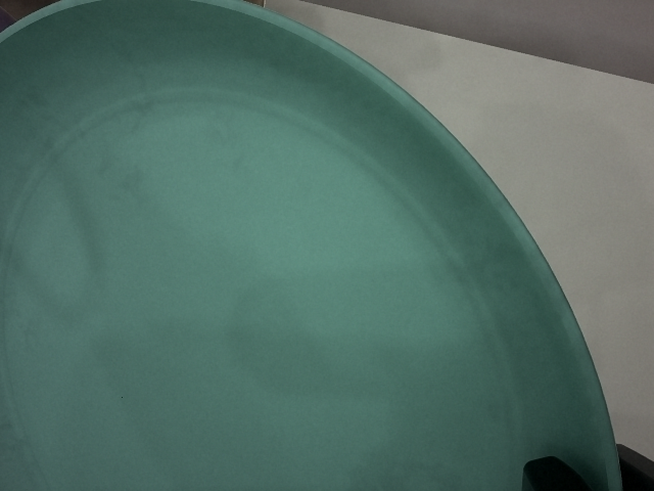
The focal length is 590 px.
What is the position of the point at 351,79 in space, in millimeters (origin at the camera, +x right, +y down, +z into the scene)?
(4, -30, 107)

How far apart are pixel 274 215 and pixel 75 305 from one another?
0.075 m

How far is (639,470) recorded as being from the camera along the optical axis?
0.317ft

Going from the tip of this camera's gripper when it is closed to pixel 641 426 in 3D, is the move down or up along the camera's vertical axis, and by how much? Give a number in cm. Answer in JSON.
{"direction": "down", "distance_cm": 2.5}

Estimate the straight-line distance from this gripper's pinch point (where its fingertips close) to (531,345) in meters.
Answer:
0.031

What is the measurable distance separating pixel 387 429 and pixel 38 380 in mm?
117

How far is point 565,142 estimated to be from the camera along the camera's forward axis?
312 mm

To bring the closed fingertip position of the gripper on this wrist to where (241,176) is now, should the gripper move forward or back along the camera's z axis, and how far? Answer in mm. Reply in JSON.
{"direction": "forward", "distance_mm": 26}

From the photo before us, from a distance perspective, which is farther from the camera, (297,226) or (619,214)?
(619,214)

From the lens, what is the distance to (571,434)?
0.106 m

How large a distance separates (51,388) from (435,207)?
0.451 feet

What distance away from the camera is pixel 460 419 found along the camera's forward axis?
0.409 feet

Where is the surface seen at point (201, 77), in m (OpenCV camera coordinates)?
(-0.029, -0.038, 0.134)

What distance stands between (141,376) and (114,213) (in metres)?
0.046

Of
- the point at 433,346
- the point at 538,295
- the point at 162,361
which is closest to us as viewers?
the point at 538,295

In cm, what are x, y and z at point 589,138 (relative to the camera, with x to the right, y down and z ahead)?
(13.8, -5.6, 30.9)

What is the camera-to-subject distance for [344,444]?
0.139 m

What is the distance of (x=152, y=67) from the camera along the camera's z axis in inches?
5.41

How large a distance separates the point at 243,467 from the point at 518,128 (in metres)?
0.245

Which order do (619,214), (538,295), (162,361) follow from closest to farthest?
(538,295), (162,361), (619,214)

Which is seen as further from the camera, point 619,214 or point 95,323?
point 619,214

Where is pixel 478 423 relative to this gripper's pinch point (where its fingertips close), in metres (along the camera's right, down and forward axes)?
(-0.014, -0.011, 0.012)

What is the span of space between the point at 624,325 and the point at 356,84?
20.9 centimetres

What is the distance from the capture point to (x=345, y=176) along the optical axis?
125mm

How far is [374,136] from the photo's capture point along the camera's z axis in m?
0.117

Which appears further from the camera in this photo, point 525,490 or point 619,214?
point 619,214

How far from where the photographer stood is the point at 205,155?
0.140 meters
